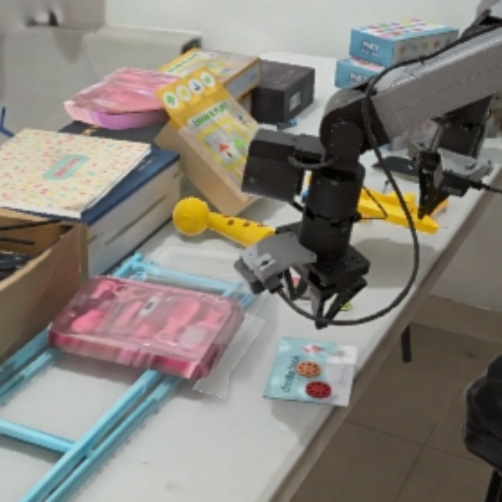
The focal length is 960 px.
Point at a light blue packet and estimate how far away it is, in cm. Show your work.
Position in the image: (301, 349)
Edge pixels: (273, 366), (352, 376)
Size in pixels = sqrt((352 - 273)^2 + (376 - 366)^2) = 80 px
Actual size ≈ 9.4 cm
Depth = focal length * actual size / size in pixels = 960 * 9.4 / 80 = 112.8 cm
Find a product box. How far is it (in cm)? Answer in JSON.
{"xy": [227, 128], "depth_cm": 161.2}
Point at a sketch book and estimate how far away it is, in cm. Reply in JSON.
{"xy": [85, 173], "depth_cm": 146.8}
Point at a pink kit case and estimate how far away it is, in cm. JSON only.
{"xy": [215, 378], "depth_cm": 114.3}
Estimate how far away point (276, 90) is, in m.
1.936
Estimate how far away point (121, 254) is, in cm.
144.3
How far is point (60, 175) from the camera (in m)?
1.466
